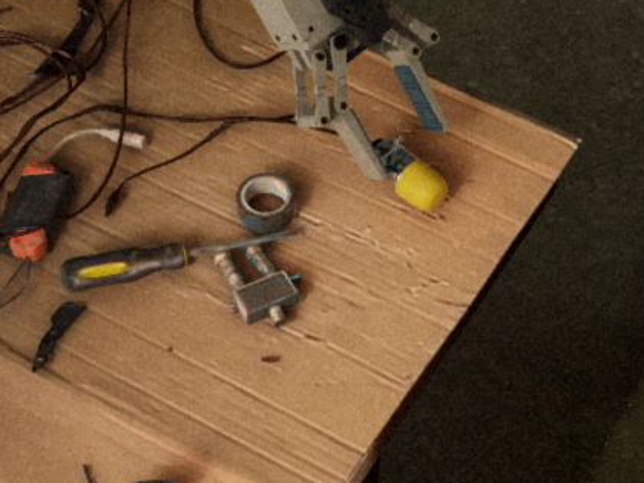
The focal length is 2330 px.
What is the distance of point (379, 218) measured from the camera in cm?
165.8

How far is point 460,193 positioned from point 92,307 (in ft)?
0.906

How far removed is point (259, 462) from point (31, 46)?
1.302 ft

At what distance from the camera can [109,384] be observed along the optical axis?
1.578m

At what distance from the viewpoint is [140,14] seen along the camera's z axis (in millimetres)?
1773

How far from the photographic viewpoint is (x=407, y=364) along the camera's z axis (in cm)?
158.5

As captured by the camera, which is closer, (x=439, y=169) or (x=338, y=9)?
(x=338, y=9)

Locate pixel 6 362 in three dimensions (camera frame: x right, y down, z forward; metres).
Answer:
(-0.215, 0.083, 1.588)

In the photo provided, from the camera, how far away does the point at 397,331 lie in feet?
5.251

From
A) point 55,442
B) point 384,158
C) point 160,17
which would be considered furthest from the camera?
point 160,17

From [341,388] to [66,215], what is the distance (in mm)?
244

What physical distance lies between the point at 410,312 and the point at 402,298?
0.042 feet

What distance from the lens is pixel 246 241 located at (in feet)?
5.364

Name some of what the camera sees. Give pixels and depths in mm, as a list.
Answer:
- metal connector (256, 302): 1596 mm

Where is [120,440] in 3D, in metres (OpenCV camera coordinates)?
(-0.134, 0.133, 1.551)

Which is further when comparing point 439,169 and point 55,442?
point 439,169

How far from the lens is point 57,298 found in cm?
161.9

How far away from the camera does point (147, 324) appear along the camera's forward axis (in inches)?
63.23
